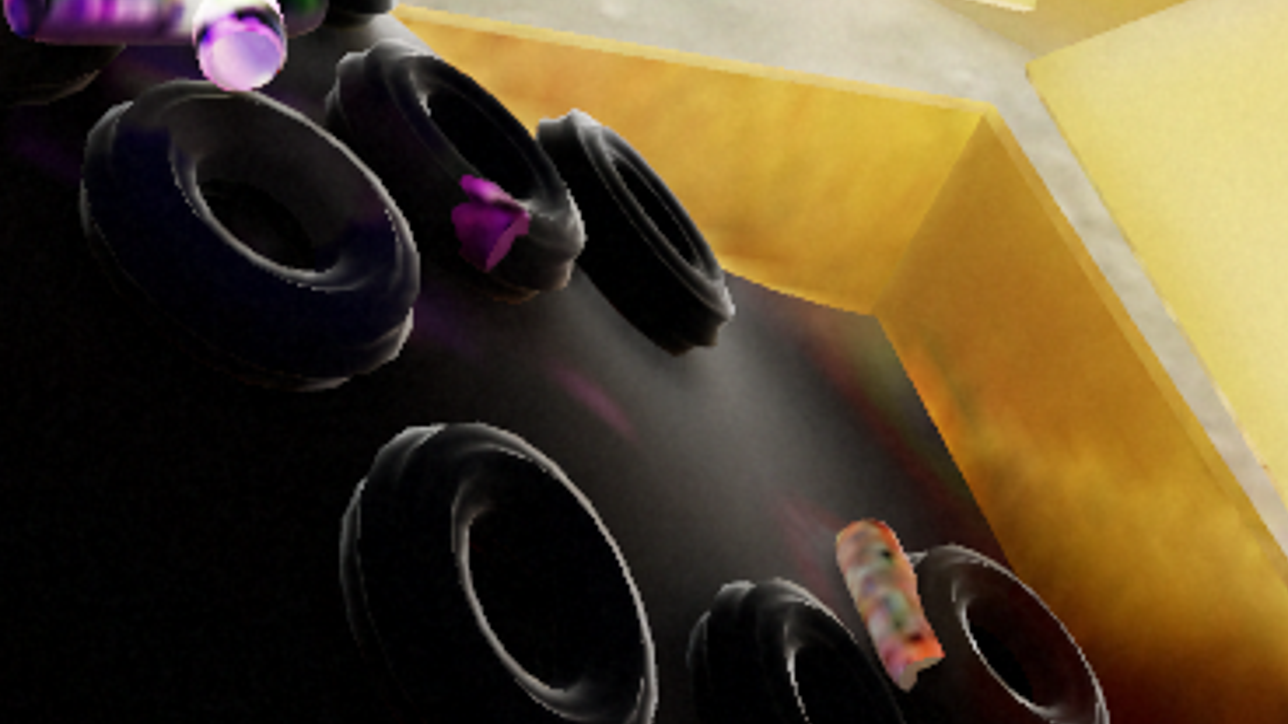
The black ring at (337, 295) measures 5 cm across.
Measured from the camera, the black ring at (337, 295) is 30 cm away.
